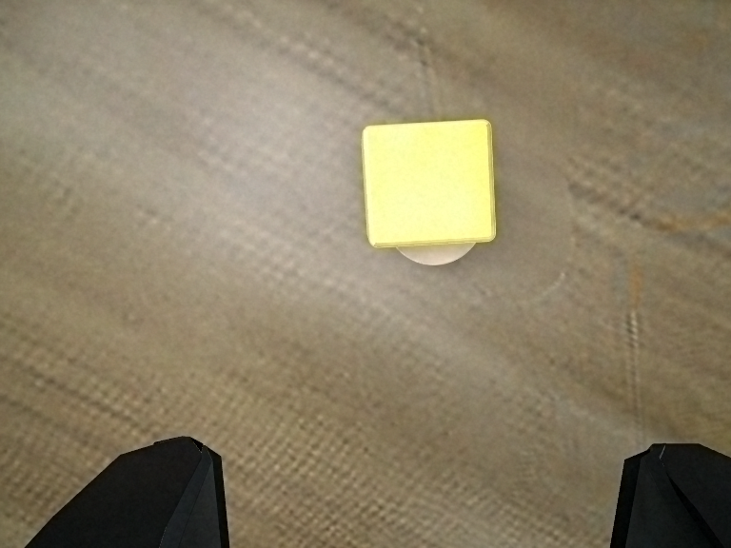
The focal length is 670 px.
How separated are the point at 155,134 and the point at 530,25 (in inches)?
4.87

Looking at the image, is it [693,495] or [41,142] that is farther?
[41,142]

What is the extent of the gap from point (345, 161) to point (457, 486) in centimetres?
11.6

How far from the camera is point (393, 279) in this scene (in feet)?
0.718

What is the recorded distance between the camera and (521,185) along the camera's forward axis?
0.709 feet

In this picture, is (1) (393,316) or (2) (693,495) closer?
(2) (693,495)

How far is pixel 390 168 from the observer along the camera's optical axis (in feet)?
0.513

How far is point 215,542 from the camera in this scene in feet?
0.262

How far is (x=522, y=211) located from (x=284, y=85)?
8.7 centimetres

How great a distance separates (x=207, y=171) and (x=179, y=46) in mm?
40

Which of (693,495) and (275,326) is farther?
(275,326)

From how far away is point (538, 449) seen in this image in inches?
8.90

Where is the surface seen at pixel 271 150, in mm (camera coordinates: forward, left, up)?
(213, 30, 39)

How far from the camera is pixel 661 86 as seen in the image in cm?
21.4

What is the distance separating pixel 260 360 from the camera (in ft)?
0.724

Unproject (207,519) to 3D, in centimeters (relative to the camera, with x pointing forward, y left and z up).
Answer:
(7.6, 1.8, -2.8)

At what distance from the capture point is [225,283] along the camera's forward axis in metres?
0.218
